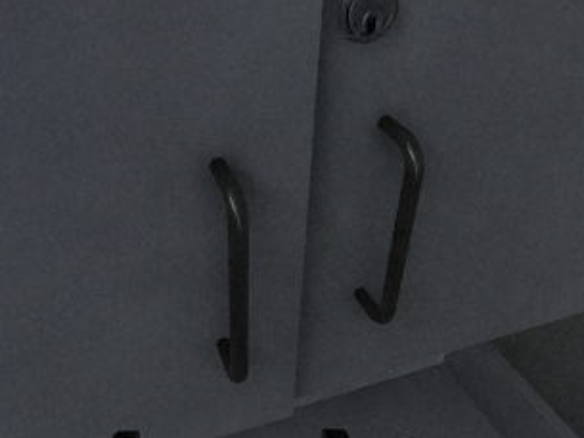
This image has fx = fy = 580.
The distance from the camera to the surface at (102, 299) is 240 millimetres.
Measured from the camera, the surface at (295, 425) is 885 millimetres away.
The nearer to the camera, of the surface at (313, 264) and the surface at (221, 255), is the surface at (221, 255).
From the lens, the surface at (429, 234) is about 314 millimetres away.
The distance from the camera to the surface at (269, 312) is 284 millimetres.
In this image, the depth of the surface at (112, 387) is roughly 272 millimetres.
